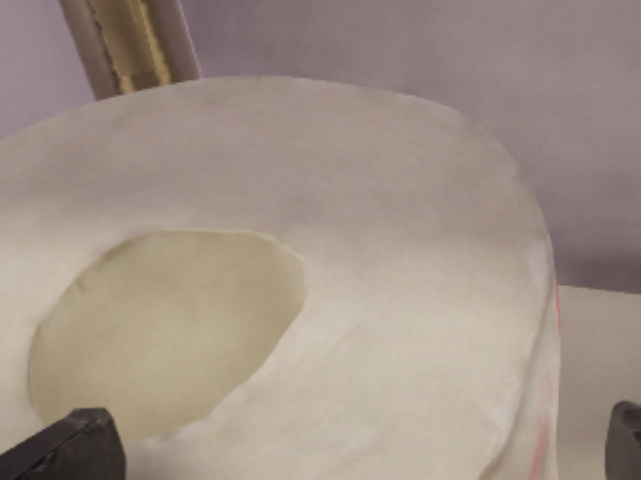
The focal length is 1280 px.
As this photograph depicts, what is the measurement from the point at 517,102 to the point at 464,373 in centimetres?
16.0

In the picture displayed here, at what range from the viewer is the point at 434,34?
300 millimetres

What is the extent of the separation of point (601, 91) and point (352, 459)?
0.554 feet

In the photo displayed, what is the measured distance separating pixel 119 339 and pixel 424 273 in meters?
0.055

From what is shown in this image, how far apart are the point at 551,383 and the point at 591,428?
0.430 ft

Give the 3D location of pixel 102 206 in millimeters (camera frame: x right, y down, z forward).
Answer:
(-33, -5, 196)

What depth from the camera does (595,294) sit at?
1.048 feet

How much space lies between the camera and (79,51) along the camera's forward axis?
0.283 m

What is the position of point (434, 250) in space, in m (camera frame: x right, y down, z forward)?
(0.016, 0.001, 0.175)

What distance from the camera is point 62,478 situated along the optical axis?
12.8 centimetres

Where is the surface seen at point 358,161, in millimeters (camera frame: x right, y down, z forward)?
(6, -12, 192)

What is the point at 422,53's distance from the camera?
30.5 cm

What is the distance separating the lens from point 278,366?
0.540 feet

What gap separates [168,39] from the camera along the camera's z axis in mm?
280

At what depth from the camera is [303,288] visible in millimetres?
187

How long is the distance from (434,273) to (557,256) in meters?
0.175

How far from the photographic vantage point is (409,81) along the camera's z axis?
0.313 m
